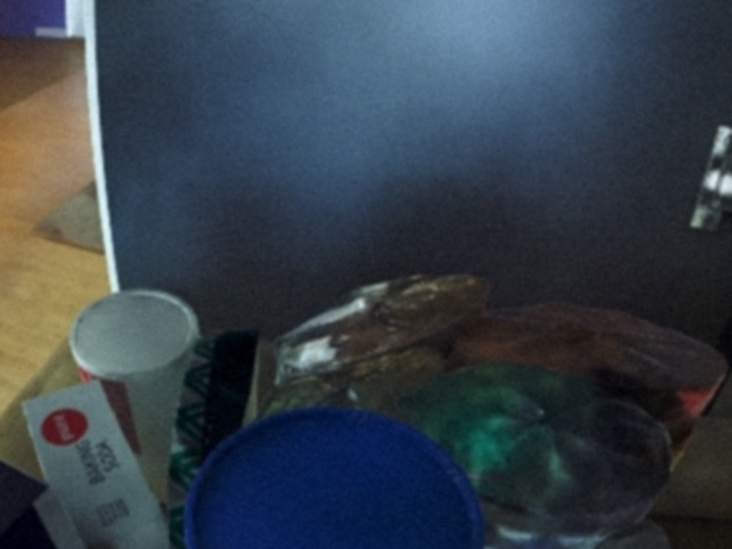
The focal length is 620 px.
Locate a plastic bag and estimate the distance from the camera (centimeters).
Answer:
(368, 335), 27.6 centimeters

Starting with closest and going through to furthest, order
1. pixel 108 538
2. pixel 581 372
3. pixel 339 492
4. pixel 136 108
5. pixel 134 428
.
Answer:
pixel 339 492 → pixel 108 538 → pixel 581 372 → pixel 134 428 → pixel 136 108

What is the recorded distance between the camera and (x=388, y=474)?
0.526 ft

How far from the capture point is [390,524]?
14.7cm

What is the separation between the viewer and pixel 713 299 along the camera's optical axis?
32.0 cm

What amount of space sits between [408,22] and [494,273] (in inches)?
5.71

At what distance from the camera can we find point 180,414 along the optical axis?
25.5 centimetres

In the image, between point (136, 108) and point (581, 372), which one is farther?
point (136, 108)

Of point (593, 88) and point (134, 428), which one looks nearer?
point (593, 88)

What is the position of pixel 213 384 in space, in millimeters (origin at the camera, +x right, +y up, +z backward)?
(-69, -51, -277)

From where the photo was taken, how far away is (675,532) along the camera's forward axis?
0.36m

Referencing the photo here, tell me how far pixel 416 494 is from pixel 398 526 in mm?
11

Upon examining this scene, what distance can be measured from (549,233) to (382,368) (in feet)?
0.43

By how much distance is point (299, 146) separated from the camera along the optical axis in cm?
32.9

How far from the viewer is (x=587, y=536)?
20.4cm

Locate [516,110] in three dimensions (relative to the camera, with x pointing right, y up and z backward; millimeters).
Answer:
(73, 80, -291)

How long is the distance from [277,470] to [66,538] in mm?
87

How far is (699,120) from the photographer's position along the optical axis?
10.63 inches
